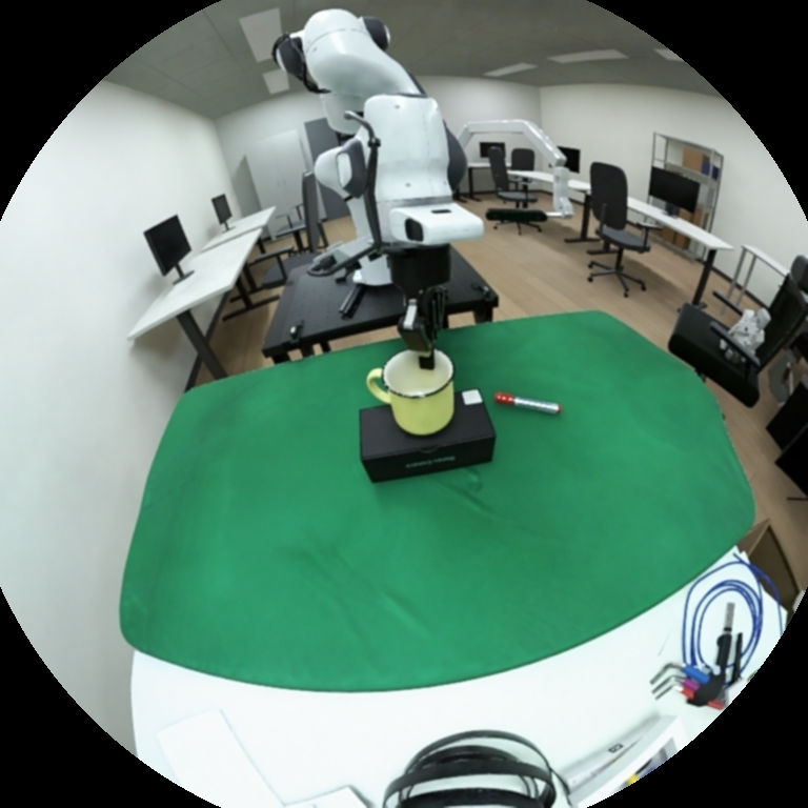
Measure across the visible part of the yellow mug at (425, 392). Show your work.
Physical size ~ 11.6 cm
Endpoints: (394, 355), (449, 420)
Size in the image = sqrt((449 - 394)**2 + (420 - 355)**2) = 85 px
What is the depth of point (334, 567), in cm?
39.9
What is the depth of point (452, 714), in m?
0.245
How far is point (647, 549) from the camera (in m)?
0.324
